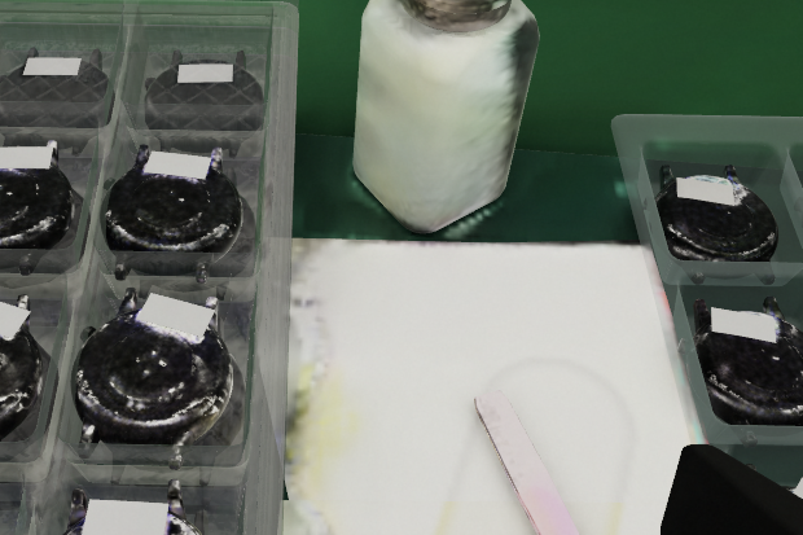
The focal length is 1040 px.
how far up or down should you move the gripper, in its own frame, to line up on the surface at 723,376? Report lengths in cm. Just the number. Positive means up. -12.2
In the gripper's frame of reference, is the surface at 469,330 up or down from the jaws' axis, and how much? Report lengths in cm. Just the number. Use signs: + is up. -12.3
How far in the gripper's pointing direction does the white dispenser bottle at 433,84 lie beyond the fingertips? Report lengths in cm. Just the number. 21.9
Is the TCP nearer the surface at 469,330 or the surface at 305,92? surface at 469,330
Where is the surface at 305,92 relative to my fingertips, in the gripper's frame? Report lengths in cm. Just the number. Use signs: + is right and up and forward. 1.3, -8.4, 32.4
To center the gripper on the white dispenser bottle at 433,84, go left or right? right
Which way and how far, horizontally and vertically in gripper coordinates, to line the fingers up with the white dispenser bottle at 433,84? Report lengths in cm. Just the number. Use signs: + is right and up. 5.0, -3.9
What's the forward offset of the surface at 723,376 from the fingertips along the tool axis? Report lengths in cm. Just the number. 17.5
